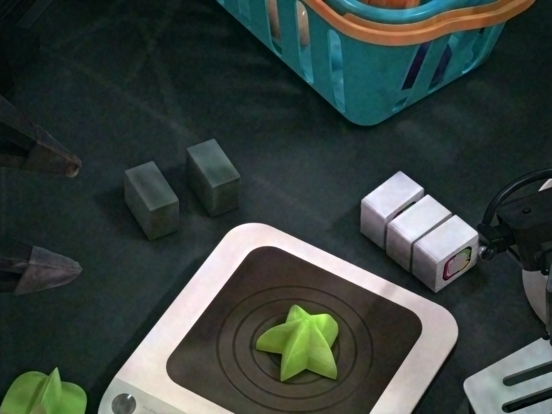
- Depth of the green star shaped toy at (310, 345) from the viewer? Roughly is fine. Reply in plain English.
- Around 100 centimeters.
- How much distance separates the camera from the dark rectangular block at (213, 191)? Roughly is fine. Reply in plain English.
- I'd estimate 111 centimeters.
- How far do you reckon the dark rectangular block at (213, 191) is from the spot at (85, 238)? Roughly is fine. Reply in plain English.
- It's about 8 centimeters.
